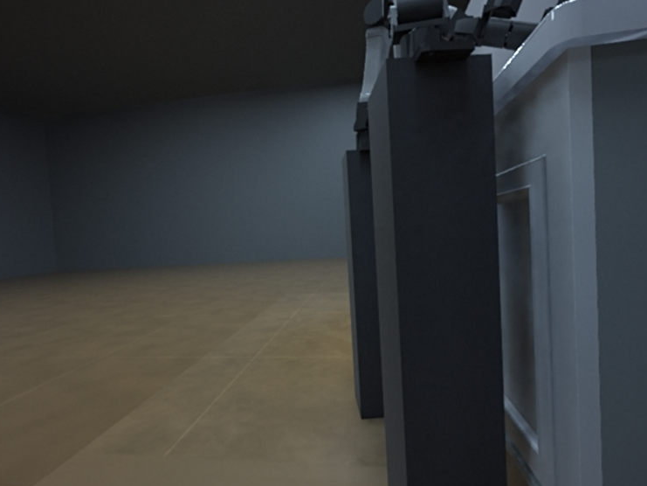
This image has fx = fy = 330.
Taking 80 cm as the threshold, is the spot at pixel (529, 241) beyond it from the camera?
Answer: No
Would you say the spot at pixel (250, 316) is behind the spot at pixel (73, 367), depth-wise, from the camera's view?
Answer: Yes
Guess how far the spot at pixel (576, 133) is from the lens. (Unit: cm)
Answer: 34.4 cm or so.
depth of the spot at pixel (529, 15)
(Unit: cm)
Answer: Roughly 166.8 cm.
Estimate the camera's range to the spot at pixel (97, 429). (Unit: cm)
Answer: 99.8 cm.
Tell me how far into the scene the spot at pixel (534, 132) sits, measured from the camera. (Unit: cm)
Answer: Around 41.7 cm.
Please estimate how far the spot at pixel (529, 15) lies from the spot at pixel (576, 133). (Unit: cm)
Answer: Around 183.7 cm.
